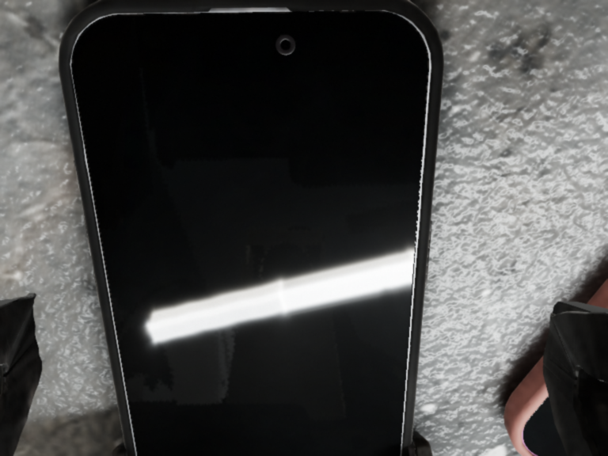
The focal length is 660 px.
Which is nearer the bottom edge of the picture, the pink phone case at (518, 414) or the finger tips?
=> The pink phone case at (518, 414).
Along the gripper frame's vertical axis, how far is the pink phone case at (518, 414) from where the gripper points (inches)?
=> down 1.8
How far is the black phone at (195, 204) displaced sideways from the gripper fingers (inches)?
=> left 0.8
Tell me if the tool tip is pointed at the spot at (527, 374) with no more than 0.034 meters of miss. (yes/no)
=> No.
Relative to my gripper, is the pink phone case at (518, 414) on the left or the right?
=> right
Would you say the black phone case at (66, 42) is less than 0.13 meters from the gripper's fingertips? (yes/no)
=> Yes.
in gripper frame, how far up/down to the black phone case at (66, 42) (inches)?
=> up 1.9
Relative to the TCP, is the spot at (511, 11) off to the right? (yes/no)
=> Yes.
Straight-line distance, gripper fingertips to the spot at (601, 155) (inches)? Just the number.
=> 3.3
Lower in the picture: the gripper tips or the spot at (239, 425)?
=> The spot at (239, 425).
